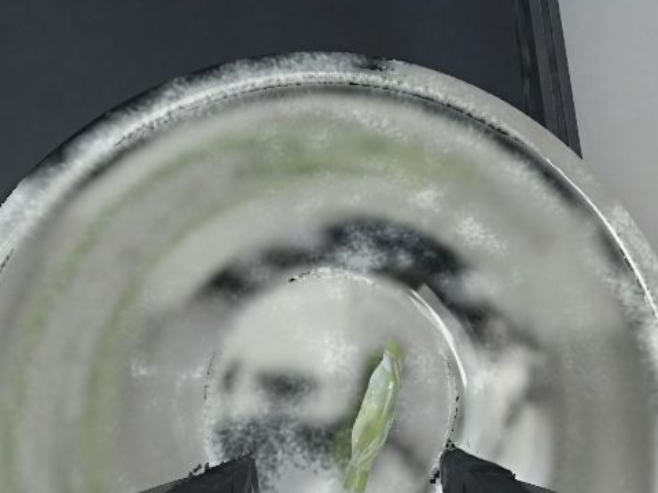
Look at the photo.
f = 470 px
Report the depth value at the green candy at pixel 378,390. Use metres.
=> In this image, the depth of the green candy at pixel 378,390 is roughly 0.201 m.
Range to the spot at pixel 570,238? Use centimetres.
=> The camera sees the spot at pixel 570,238 at a depth of 18.5 cm.
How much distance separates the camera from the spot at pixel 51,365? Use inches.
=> The camera is separated from the spot at pixel 51,365 by 6.3 in.
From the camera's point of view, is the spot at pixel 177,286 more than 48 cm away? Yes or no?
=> No
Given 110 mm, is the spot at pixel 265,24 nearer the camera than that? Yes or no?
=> No
